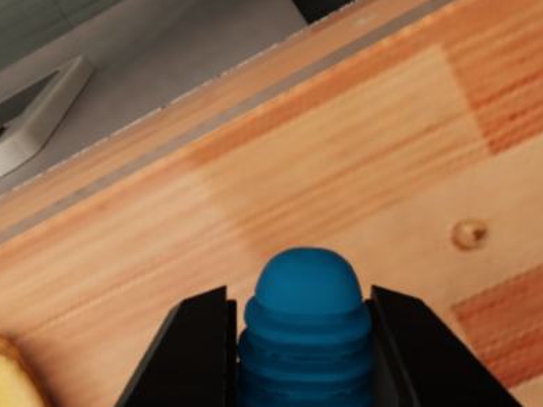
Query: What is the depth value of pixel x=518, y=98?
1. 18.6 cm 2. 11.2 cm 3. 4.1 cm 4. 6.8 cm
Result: 1. 18.6 cm
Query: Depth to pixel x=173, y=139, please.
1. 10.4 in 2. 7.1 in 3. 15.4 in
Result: 2. 7.1 in
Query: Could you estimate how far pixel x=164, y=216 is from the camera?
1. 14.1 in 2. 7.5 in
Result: 2. 7.5 in
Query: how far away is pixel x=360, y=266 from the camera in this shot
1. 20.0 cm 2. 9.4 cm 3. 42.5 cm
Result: 1. 20.0 cm
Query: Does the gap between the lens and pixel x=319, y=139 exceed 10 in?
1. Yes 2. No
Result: 2. No
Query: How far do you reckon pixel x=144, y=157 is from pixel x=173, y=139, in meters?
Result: 0.008 m
